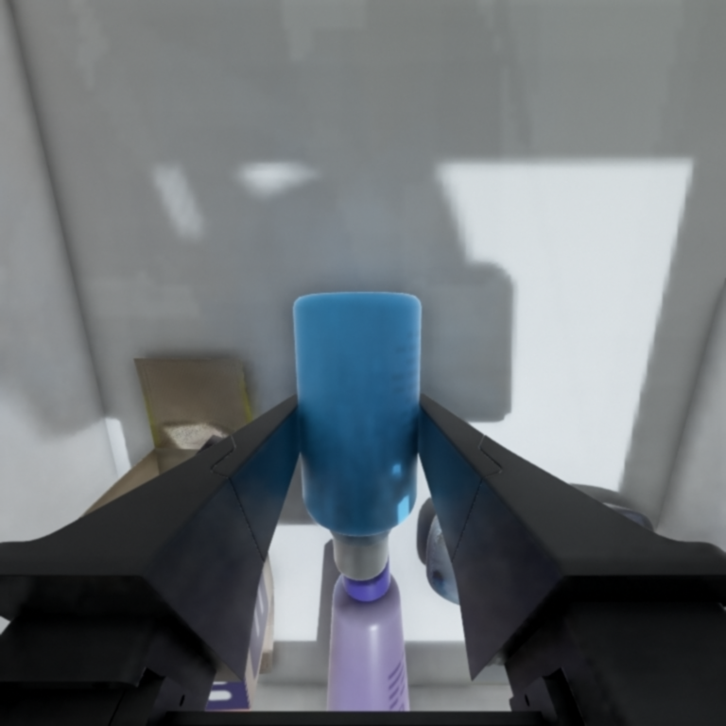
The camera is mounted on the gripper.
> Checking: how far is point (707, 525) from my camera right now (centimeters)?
12.6 cm
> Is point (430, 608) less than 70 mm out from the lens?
nope
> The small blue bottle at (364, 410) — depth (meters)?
0.081 m
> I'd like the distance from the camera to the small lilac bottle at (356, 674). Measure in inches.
4.9 in
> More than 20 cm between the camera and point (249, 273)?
nope
